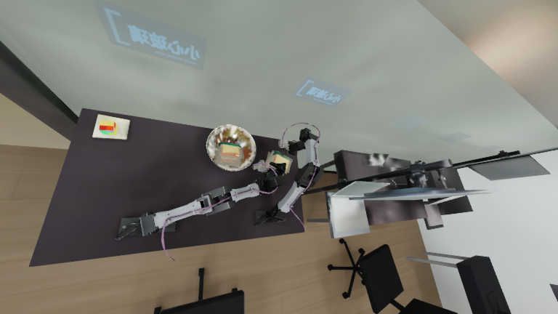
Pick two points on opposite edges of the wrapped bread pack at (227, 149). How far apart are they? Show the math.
True size ≈ 15.3 cm
Edge pixels: (217, 148), (243, 151)
Apparent size = √((243 − 217)² + (151 − 148)²) = 26 px
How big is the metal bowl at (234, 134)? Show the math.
True size ≈ 28.4 cm
Edge pixels: (206, 147), (256, 147)
Apparent size = 256 − 206 = 50 px
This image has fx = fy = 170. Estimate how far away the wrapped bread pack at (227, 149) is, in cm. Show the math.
Distance from the camera = focal length × true size / apparent size = 170 × 15.3 / 26 = 100.0 cm
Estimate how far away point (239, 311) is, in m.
1.108
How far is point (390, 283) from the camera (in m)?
1.737
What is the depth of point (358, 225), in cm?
122.6
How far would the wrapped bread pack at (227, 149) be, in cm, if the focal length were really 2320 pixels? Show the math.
Distance from the camera = focal length × true size / apparent size = 2320 × 15.3 / 26 = 1365.2 cm
